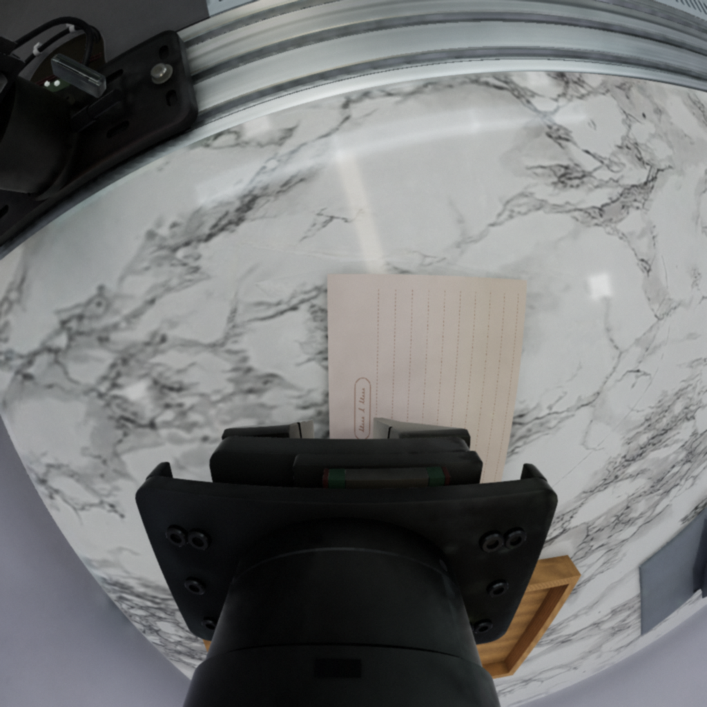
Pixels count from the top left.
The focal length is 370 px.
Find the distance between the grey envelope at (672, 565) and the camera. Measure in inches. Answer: Approx. 9.5 inches
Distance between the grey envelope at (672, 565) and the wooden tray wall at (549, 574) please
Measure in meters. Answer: Approx. 0.215 meters
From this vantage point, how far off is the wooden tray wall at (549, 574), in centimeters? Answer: Approx. 21.1 centimeters
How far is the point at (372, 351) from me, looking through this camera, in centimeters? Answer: Approx. 18.4 centimeters
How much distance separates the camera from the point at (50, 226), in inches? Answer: Approx. 6.5 inches
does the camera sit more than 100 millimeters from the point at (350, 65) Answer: Yes
